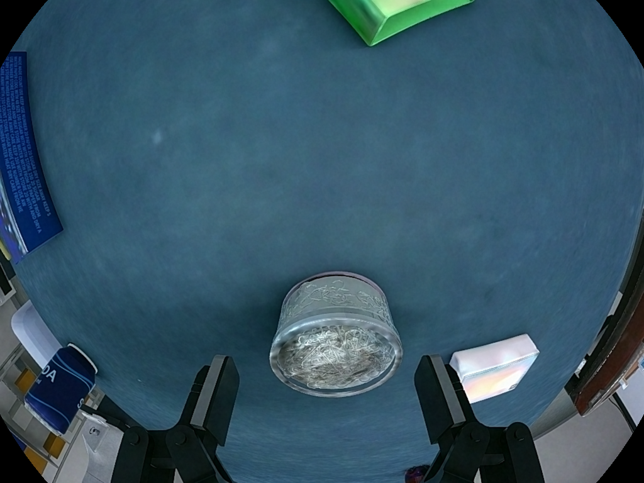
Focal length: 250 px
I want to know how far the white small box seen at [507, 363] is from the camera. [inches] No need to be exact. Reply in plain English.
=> Around 5 inches.
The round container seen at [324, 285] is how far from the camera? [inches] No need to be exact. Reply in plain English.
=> The depth is 4 inches.
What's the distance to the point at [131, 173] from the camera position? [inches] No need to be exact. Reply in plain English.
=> The camera is 4 inches from the point at [131, 173].
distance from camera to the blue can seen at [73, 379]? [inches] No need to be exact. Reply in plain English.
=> I'd estimate 6 inches.
